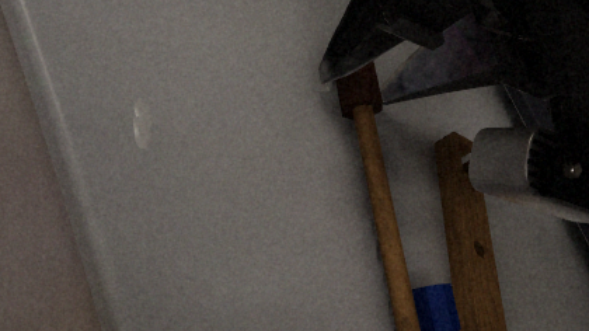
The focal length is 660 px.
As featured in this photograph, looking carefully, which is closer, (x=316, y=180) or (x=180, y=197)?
(x=180, y=197)

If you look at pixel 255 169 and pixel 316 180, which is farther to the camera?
pixel 316 180

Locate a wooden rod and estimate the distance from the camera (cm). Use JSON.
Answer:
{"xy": [363, 98], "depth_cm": 31.3}

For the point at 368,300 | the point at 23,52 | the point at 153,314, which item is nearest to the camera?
the point at 153,314

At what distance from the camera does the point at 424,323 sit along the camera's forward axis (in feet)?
0.920

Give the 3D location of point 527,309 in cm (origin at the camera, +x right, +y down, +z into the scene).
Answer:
(12.6, 7.8, 35.6)

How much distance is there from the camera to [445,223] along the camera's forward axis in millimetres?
340

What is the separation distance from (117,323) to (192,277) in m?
0.033

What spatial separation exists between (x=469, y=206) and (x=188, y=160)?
160 millimetres

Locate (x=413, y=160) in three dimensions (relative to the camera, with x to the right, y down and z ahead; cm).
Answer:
(6.3, -0.3, 35.0)

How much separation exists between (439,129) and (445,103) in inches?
1.02

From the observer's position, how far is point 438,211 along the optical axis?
0.344m

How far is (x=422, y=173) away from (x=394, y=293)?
90mm

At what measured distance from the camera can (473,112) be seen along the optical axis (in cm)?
41.6

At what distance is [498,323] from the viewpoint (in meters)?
0.312

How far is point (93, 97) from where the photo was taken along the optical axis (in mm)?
237

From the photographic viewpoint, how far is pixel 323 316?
0.261m

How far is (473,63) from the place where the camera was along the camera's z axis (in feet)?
0.996
